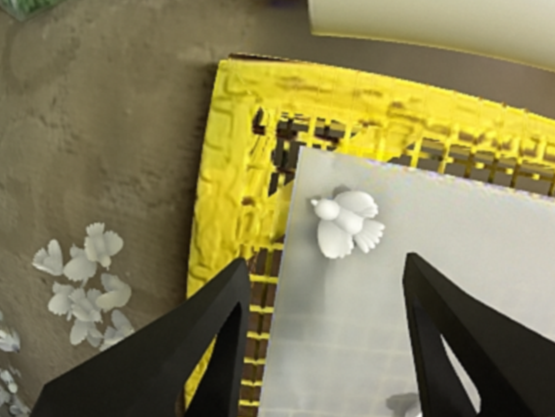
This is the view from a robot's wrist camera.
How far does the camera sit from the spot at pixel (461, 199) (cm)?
Somewhere near 13.2 centimeters.

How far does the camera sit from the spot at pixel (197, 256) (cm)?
Somewhere near 15.4 centimeters.

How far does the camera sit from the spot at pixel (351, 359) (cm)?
Somewhere near 15.8 centimeters.

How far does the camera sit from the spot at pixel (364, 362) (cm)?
Somewhere near 15.8 centimeters.

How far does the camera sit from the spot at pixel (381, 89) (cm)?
Somewhere near 12.9 centimeters.

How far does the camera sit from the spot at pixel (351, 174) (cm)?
Somewhere near 13.8 centimeters.

